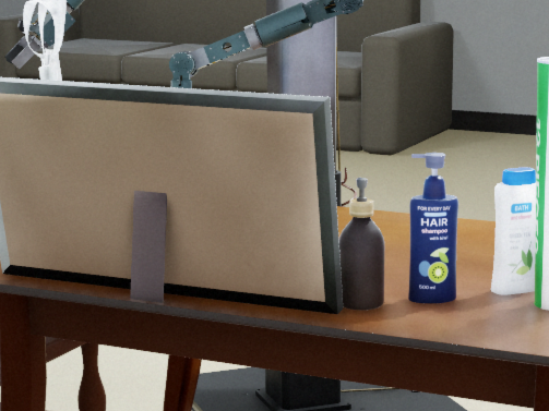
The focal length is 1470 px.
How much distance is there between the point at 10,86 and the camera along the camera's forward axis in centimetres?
242.3

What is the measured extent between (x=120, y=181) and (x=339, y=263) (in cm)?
38.7

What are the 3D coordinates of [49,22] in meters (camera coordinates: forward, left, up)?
(3.327, 0.504, 0.411)

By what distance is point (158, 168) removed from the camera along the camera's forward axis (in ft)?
7.744

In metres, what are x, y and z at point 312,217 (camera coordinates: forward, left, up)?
(2.274, -0.059, -0.019)

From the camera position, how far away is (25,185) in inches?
97.84

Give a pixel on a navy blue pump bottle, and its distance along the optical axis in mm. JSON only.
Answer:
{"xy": [437, 260], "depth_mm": 2350}

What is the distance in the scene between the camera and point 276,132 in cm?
224.7

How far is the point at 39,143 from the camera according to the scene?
244.1cm

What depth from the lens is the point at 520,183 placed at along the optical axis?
2.383m

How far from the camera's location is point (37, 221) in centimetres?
250.2

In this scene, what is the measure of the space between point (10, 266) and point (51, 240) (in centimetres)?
11.0

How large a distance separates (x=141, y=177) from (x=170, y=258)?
0.145 meters

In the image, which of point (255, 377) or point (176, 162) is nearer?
point (176, 162)

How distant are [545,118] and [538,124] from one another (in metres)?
0.020

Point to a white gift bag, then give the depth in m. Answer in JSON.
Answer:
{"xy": [58, 15], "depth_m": 2.642}

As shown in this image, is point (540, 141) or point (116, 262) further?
point (116, 262)

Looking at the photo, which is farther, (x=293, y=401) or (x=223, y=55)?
(x=293, y=401)

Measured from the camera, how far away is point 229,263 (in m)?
2.369

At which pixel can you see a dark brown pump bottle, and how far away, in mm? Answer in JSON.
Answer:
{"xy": [367, 263], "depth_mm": 2318}
